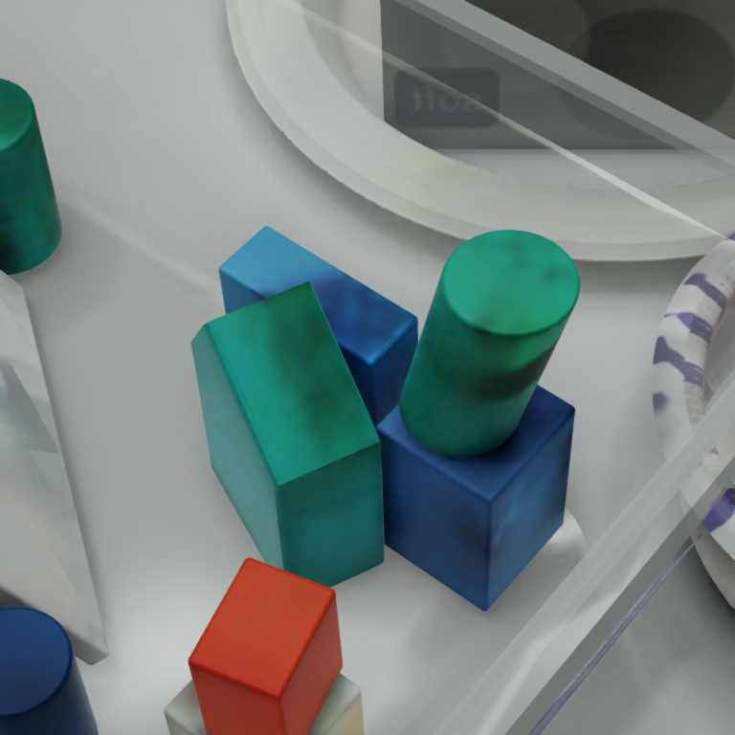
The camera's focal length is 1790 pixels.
<question>At what distance from the camera does the green cylinder at (480, 332) appear? (Unit: inches) No need to be exact. Number only.</question>
<answer>13</answer>
<question>What distance separates the green block at (253, 381) from pixel (336, 567)? (Unit: inches) No need to be exact. Number only.</question>
<answer>2</answer>
<question>Please verify whether the lens is less than 7 in from the red block at (280, 663). Yes or no?</question>
<answer>No</answer>
<question>Is the green block at (253, 381) more distant from the camera than 24 in? Yes or no?</question>
<answer>No</answer>
<question>Tell me if pixel (654, 24) is farther away than pixel (446, 487). Yes or no?</question>
<answer>Yes</answer>
<question>How far away from the viewer does pixel (656, 629) sit? (Unit: inches) No need to be exact. Number only.</question>
<answer>16</answer>
